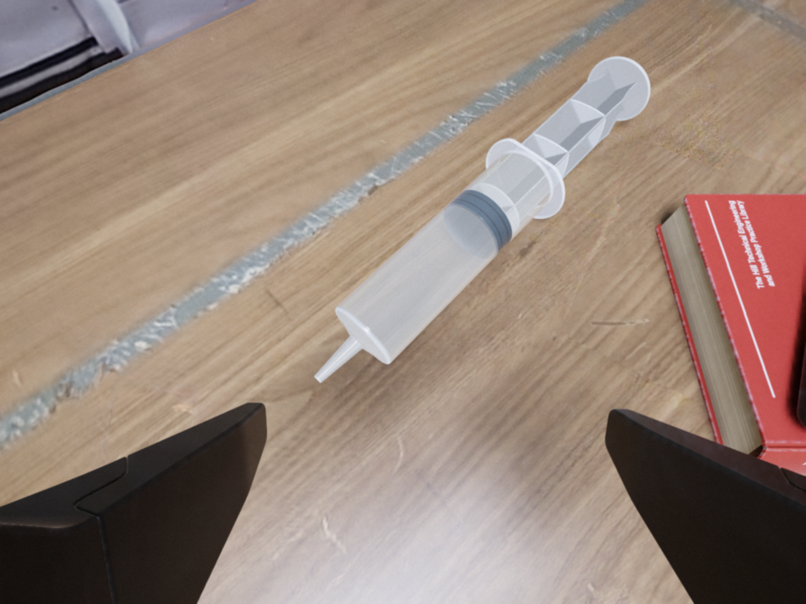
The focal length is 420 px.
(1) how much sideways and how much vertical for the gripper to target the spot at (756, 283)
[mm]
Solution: 204 to the right, 7 up
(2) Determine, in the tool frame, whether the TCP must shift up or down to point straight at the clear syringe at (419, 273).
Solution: up
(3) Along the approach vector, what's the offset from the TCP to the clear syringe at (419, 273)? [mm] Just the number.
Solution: 144
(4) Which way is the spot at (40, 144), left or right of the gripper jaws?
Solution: left
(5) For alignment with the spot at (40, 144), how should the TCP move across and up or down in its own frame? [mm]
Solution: 309 to the left, 101 up
